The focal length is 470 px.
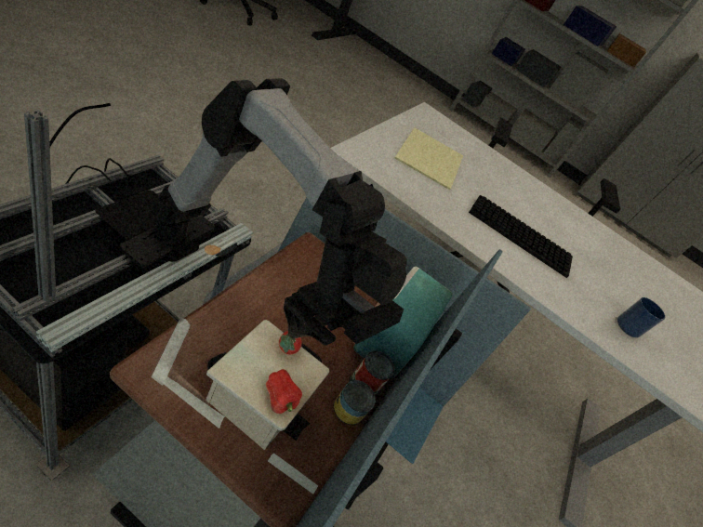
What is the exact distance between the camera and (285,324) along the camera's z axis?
0.988 meters

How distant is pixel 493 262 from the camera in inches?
36.50

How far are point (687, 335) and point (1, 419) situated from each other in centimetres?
202.5

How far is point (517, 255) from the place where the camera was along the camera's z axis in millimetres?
1430

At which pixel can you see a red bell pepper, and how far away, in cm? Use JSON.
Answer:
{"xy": [280, 386], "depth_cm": 72.5}

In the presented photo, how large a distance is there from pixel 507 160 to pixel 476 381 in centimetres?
93.4

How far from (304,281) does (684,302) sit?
1.398 metres

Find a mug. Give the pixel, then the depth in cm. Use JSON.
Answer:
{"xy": [632, 322], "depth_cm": 134.1}

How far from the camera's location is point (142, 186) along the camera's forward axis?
3.760 feet

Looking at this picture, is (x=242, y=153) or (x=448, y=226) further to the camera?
(x=448, y=226)

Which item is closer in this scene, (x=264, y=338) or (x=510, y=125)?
(x=264, y=338)

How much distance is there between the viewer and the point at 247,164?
243.3cm

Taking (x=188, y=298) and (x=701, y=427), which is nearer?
(x=701, y=427)

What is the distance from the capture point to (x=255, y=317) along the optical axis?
971 millimetres

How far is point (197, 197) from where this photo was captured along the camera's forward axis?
0.857 meters

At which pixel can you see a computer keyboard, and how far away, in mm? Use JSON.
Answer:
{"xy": [510, 227], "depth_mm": 1490}

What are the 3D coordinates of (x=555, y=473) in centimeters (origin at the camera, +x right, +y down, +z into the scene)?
(79.9, 82.3, 184.9)

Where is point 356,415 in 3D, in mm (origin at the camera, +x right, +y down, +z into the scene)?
(9, 279, 865)

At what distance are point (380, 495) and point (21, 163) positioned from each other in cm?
183.9

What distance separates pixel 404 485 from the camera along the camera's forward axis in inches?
61.79
